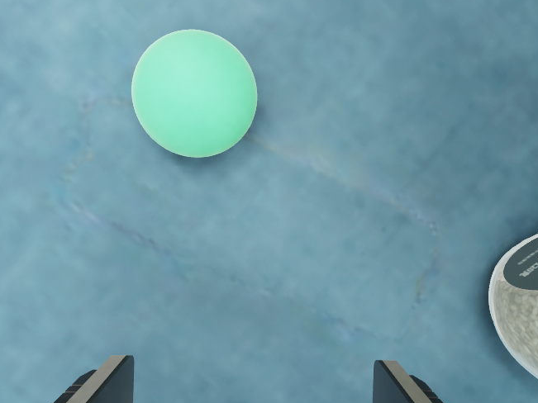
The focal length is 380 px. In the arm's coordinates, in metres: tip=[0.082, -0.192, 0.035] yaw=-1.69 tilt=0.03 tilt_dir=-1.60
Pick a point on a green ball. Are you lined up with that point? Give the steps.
Green ball: at (208, 81)
Spot straight below the gripper: (252, 306)
Error right in the image ≈ -0.024 m
Error up in the image ≈ 0.118 m
Image right, in the arm's axes = (cos(yaw), sin(yaw)) = (cos(-1.69), sin(-1.69)) = (-0.119, -0.993)
Image up, in the arm's axes = (-sin(yaw), cos(yaw)) = (0.993, -0.119)
Move = error right × image right + error up × image up = -0.024 × (-0.119, -0.993) + 0.118 × (0.993, -0.119) = (0.120, 0.010) m
Goal = tip + move = (0.082, -0.192) + (0.120, 0.010) = (0.202, -0.182) m
Distance to move = √(0.120² + 0.010²) = 0.120 m
Lined up (within 0.02 m)? 0.120 ≥ 0.02, so no
